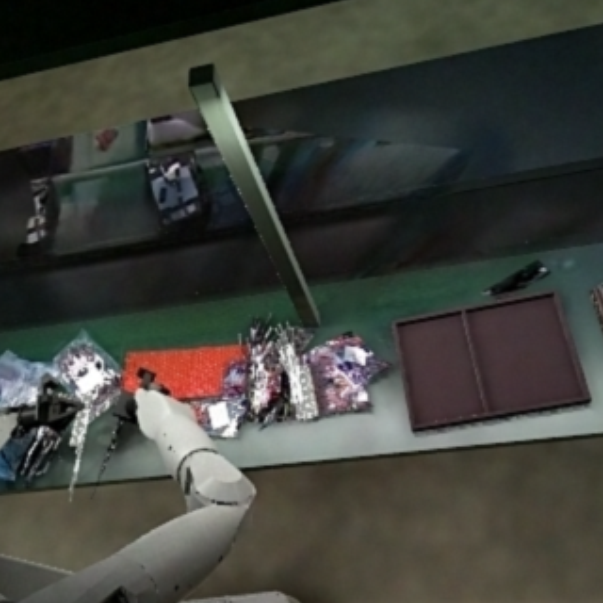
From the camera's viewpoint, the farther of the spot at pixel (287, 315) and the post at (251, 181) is the spot at pixel (287, 315).
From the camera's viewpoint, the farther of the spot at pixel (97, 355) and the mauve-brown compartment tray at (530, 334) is the spot at pixel (97, 355).
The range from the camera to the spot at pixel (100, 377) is 1.8 m.
